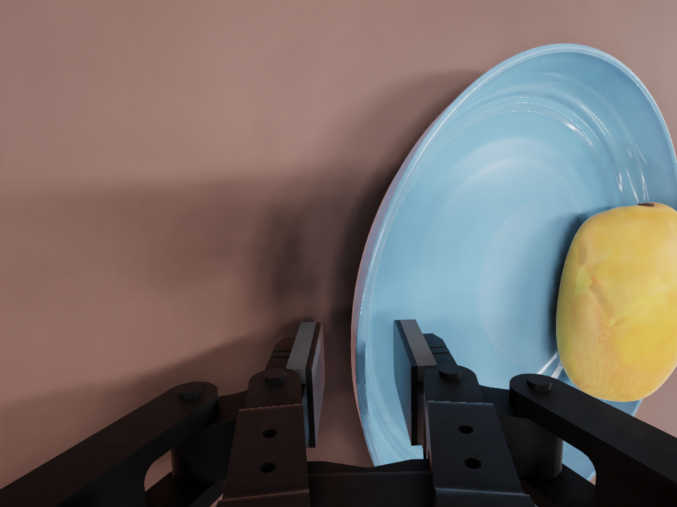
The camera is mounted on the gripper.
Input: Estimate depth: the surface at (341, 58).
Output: 15.4 cm.
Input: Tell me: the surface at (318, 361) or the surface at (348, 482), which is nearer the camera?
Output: The surface at (348, 482).
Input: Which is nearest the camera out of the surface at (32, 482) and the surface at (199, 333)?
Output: The surface at (32, 482).
